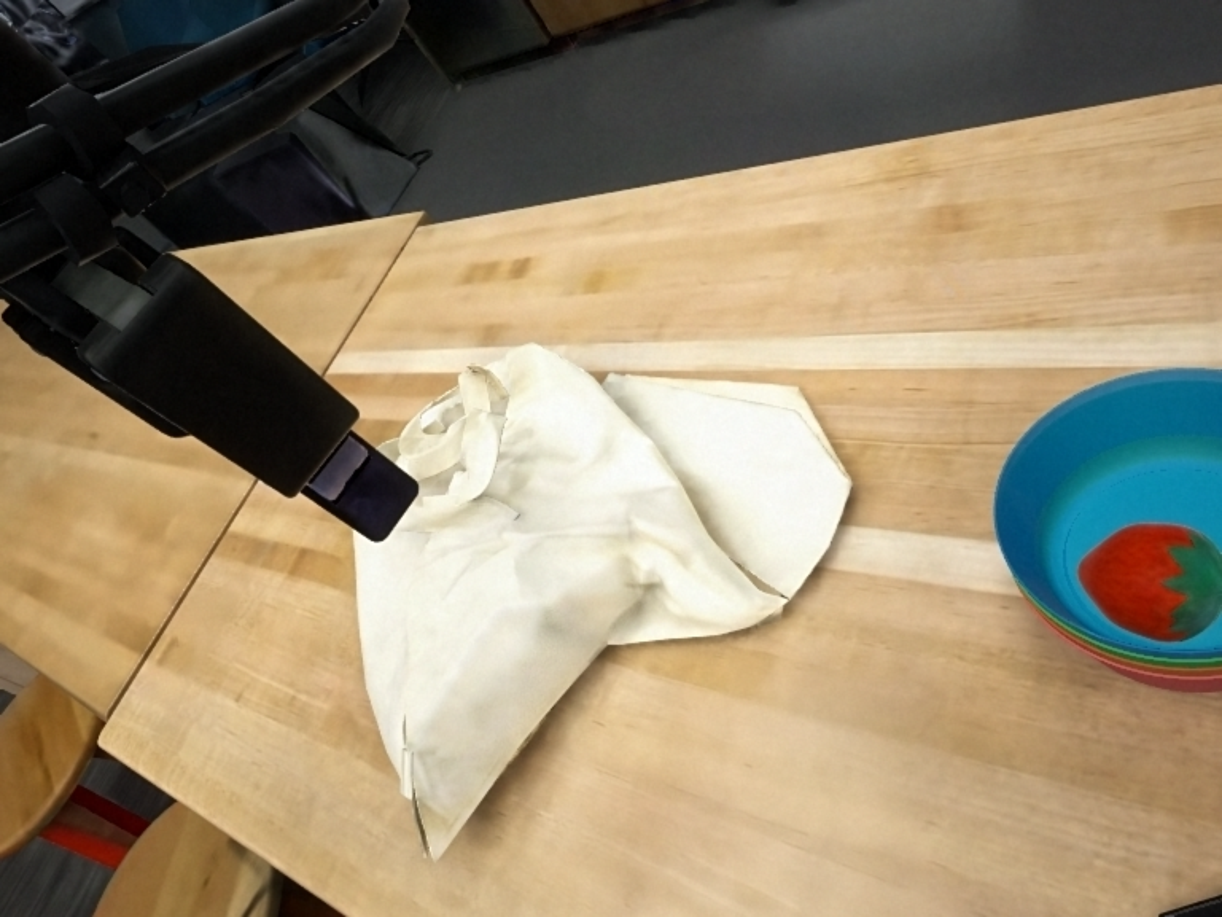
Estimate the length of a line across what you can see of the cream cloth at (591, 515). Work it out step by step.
Real size ≈ 33.1 cm
Opposite edges: (364, 674), (780, 383)
Size in pixels = √((780 - 364)² + (674 - 383)²) = 508 px
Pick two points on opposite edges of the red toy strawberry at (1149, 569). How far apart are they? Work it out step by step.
Real size ≈ 4.3 cm
Opposite edges: (1149, 522), (1149, 638)
Size in pixels = 638 - 522 = 116 px
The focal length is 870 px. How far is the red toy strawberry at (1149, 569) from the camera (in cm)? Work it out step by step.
Distance from the camera = focal length · real size / size in pixels = 870 · 4.3 / 116 = 32.2 cm
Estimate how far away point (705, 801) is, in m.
0.428
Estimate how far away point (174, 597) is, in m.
0.807
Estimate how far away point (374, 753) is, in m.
0.564
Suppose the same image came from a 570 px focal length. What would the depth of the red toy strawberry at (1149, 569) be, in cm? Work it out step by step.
Distance from the camera = focal length · real size / size in pixels = 570 · 4.3 / 116 = 21.1 cm
